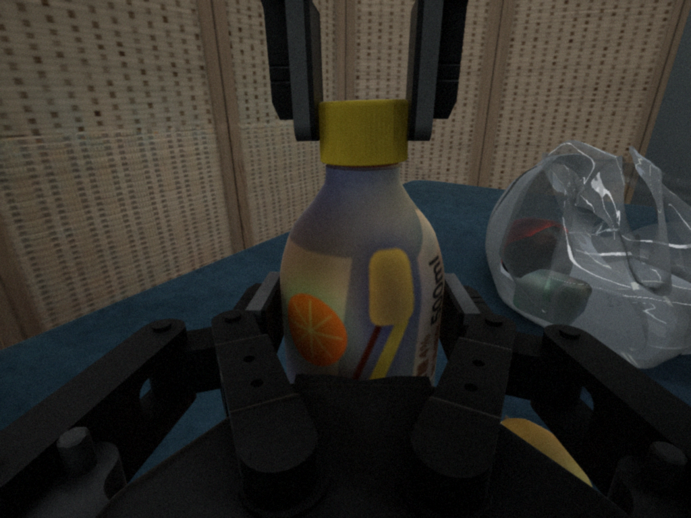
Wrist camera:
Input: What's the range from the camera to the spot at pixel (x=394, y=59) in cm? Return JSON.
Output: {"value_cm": 123}
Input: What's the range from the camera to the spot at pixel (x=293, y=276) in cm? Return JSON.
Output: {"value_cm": 12}
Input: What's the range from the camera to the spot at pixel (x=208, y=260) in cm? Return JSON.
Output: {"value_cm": 95}
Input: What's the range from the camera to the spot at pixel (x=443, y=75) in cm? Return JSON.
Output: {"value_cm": 11}
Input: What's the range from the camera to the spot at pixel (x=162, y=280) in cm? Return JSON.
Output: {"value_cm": 86}
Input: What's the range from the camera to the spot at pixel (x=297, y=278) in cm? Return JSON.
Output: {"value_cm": 12}
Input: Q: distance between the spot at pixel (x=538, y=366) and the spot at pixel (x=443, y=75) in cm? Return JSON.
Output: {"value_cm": 9}
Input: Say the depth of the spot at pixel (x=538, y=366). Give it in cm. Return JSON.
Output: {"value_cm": 10}
